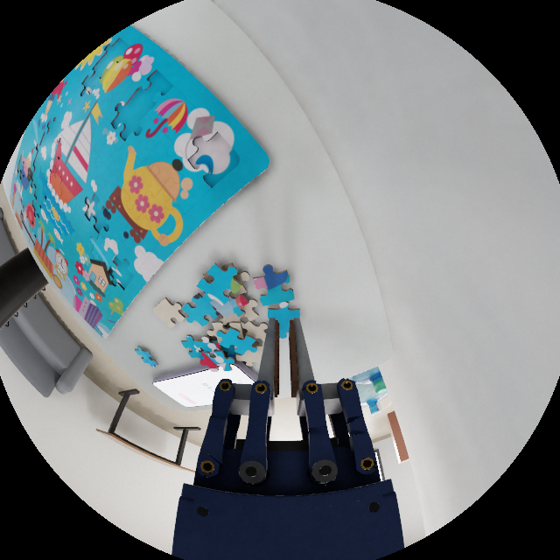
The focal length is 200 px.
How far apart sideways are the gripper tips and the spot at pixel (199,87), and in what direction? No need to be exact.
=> left 0.06 metres
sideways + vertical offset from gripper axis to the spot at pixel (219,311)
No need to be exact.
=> left 0.06 metres, then up 0.00 metres
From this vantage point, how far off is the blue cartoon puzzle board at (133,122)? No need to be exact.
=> approximately 0.09 metres
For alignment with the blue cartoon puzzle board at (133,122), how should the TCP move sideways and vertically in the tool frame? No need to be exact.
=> left 0.11 metres, then up 0.16 metres
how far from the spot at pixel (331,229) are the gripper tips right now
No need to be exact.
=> approximately 0.08 metres
